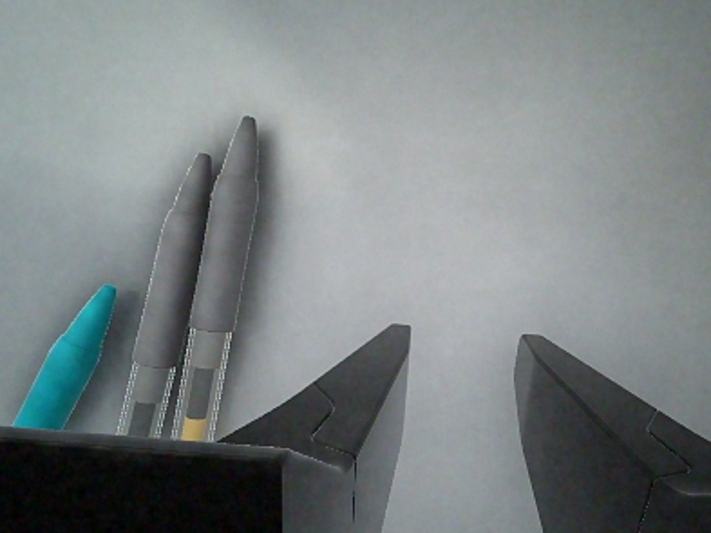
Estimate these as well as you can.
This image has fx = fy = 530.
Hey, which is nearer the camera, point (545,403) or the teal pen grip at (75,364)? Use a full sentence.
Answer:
Point (545,403) and the teal pen grip at (75,364) differ in depth, and the closer of them is point (545,403).
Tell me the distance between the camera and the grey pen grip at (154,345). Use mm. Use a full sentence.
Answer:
The scene depth at the grey pen grip at (154,345) is 145 millimetres.
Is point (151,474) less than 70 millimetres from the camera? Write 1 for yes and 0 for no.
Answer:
1
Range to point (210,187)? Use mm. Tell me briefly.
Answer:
The range from the camera to point (210,187) is 150 millimetres.
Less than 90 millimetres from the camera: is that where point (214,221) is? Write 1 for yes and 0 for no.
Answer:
0
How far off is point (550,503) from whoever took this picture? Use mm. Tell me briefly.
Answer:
The photo places point (550,503) at a depth of 80 millimetres.
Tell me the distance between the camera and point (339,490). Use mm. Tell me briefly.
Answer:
The distance between the lens and point (339,490) is 50 millimetres.
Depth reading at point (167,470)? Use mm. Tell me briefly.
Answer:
Point (167,470) lies at roughly 34 millimetres from the camera.
